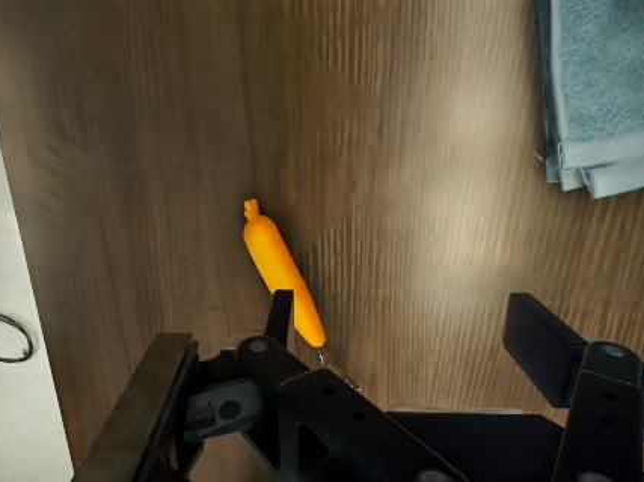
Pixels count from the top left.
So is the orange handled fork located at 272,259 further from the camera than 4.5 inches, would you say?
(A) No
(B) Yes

B

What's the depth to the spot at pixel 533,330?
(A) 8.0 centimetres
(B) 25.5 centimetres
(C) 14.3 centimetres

C

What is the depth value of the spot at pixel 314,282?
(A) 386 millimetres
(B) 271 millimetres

B

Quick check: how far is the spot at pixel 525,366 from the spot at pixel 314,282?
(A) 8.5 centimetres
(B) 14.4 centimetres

B

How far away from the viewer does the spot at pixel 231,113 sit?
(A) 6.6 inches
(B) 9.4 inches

B

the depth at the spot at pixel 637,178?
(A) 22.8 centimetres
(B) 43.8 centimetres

A

